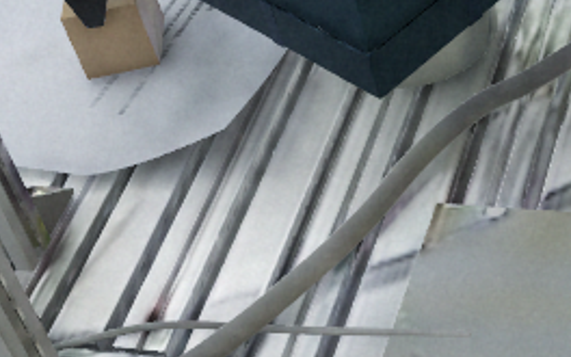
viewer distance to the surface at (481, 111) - 33.3 in.
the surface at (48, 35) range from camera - 39.8 in.
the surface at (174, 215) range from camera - 34.5 in.
